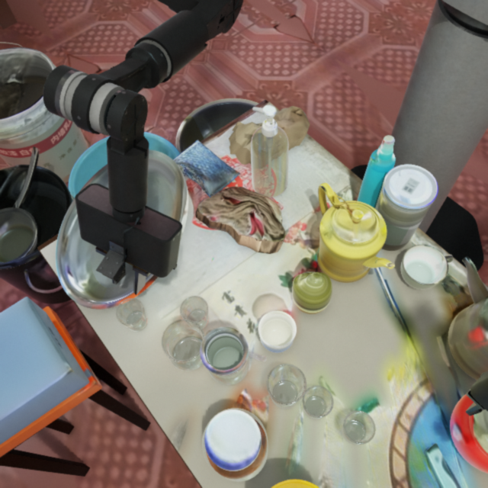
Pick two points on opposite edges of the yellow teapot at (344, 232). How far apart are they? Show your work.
Real span ≈ 10.9 cm
Opposite edges: (319, 232), (386, 232)
Span in the image = 386 - 319 = 67 px
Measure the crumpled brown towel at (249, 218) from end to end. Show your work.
Real span ≈ 18.7 cm
Opposite edges: (202, 199), (286, 234)
Span in the image = √((286 - 202)² + (234 - 199)²) = 91 px
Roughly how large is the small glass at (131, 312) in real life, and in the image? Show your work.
Real span ≈ 6.3 cm
Opposite edges: (121, 302), (145, 327)
Span in the image = √((145 - 121)² + (327 - 302)²) = 35 px
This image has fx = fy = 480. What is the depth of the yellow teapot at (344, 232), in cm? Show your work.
Depth = focal length · real span / span in the image = 480 · 10.9 / 67 = 78.1 cm
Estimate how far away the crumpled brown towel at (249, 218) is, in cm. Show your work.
Depth = focal length · real span / span in the image = 480 · 18.7 / 91 = 98.6 cm
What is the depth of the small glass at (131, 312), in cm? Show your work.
Depth = focal length · real span / span in the image = 480 · 6.3 / 35 = 86.4 cm
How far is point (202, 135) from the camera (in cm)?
172.2
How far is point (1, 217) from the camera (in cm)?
126.6
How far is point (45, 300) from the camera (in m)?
1.424
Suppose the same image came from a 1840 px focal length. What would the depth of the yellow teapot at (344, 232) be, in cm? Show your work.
Depth = focal length · real span / span in the image = 1840 · 10.9 / 67 = 299.3 cm
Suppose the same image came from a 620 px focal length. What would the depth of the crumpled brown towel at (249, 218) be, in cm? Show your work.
Depth = focal length · real span / span in the image = 620 · 18.7 / 91 = 127.4 cm
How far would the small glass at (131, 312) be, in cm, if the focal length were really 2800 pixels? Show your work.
Depth = focal length · real span / span in the image = 2800 · 6.3 / 35 = 504.0 cm
